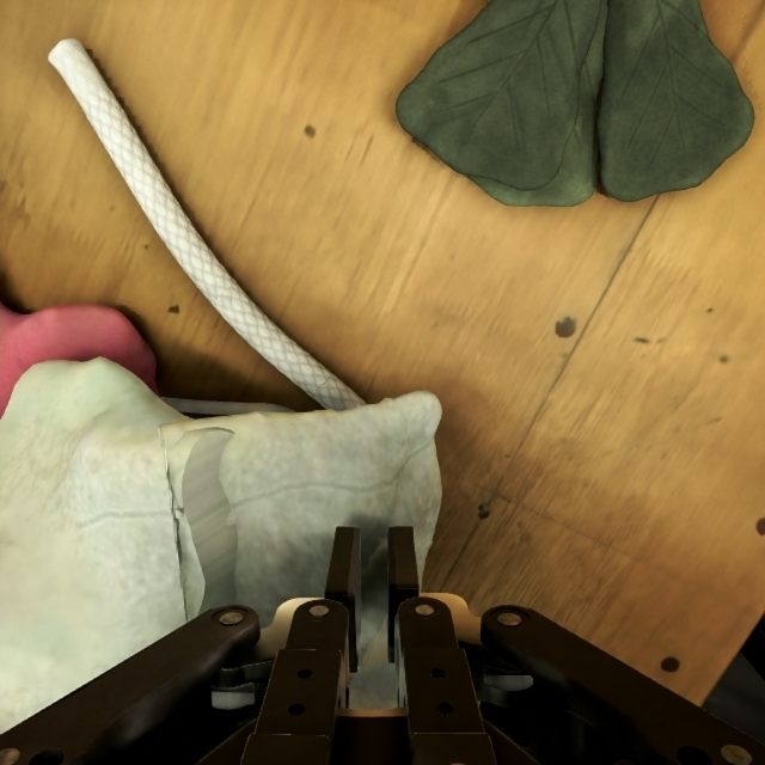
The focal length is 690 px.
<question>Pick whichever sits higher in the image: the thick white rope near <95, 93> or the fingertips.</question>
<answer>the thick white rope near <95, 93></answer>
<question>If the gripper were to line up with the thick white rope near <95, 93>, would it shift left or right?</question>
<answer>left</answer>
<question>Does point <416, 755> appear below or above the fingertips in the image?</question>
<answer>below</answer>
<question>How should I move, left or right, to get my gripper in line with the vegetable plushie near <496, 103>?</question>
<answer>right</answer>
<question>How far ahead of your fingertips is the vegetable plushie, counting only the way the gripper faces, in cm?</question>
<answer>~8.1 centimetres</answer>
